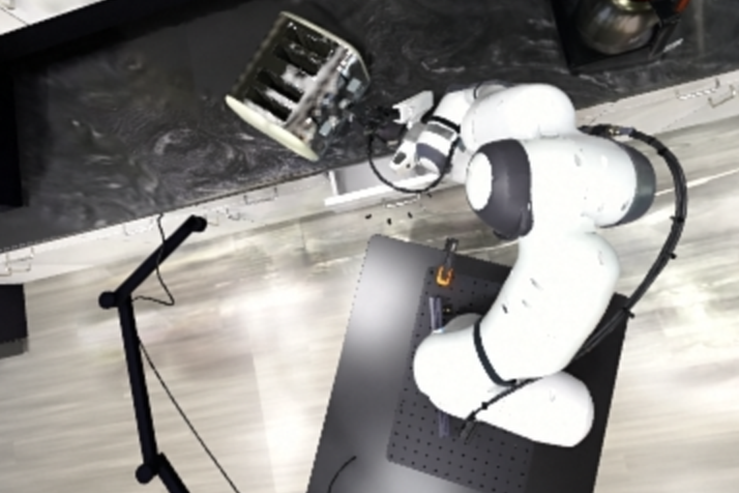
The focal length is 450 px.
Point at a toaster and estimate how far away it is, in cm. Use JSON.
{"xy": [275, 82], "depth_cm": 115.2}
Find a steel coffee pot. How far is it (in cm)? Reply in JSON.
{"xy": [623, 0], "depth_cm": 95.2}
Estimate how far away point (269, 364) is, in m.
1.989
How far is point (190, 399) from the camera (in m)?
2.036
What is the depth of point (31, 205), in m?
1.344
